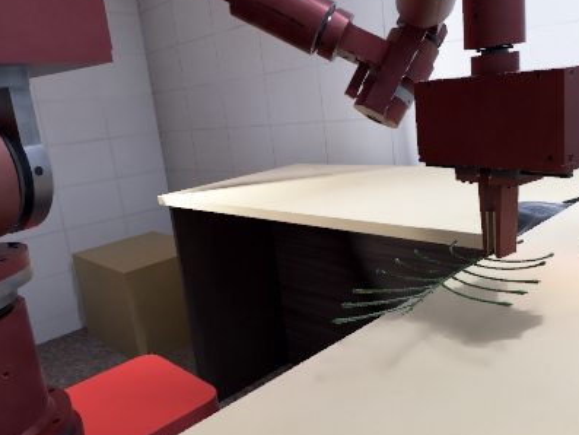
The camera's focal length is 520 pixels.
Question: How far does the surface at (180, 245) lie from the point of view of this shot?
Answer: I'd estimate 164.7 centimetres.

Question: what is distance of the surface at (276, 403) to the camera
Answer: Depth: 34.6 centimetres.

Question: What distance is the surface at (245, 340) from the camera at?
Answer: I'd say 185.9 centimetres.

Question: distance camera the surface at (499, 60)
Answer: 40.0 centimetres from the camera.

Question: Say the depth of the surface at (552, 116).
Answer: Approximately 36.6 centimetres.

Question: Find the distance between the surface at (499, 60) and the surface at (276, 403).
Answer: My estimate is 30.2 centimetres.

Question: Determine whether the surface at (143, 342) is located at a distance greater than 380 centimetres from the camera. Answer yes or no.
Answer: no

